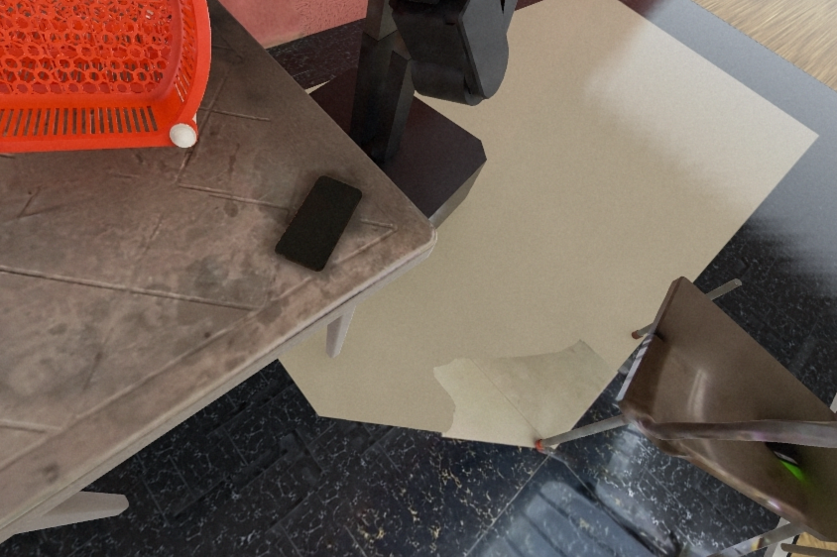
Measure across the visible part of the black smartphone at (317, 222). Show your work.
Physical size: about 7.6 cm
Edge pixels: (297, 211), (341, 235)
Apparent size = sqrt((341 - 297)^2 + (235 - 211)^2) = 50 px
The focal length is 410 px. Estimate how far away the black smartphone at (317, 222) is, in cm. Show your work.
Distance from the camera = focal length * physical size / apparent size = 410 * 7.6 / 50 = 62.3 cm
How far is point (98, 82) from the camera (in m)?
0.391
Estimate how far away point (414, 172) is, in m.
1.285
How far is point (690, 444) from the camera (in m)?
0.798
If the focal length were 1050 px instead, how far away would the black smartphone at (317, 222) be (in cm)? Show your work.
Distance from the camera = focal length * physical size / apparent size = 1050 * 7.6 / 50 = 159.6 cm
